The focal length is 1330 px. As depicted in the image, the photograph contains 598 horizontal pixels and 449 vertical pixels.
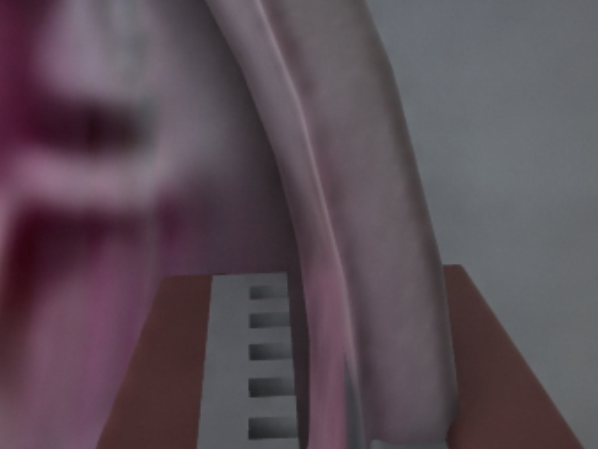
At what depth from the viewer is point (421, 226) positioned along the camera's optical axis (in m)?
0.05

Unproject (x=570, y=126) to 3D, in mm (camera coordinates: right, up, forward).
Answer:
(32, 12, 160)

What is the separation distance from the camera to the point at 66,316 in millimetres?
100

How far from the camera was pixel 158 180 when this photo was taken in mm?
103

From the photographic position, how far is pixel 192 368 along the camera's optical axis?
0.06m

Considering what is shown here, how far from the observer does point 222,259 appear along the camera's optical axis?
10.4cm

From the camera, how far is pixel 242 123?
105mm

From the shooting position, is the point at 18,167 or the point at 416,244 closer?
the point at 416,244

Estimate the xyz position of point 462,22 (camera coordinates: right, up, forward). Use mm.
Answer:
(19, 24, 159)

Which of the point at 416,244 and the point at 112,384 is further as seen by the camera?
the point at 112,384

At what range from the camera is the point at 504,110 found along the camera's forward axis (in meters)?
0.16

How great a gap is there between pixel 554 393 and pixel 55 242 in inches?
3.17

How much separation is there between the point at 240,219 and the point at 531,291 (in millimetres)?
65

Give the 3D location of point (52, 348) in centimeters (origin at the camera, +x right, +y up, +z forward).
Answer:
(-1.9, -0.9, 10.0)

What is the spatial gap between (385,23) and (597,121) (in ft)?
0.09

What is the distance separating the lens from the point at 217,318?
0.214 ft

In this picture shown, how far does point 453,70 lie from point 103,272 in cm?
7.0

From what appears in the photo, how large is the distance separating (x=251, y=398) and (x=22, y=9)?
0.05 meters

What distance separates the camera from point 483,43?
159 millimetres

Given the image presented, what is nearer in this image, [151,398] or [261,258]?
[151,398]
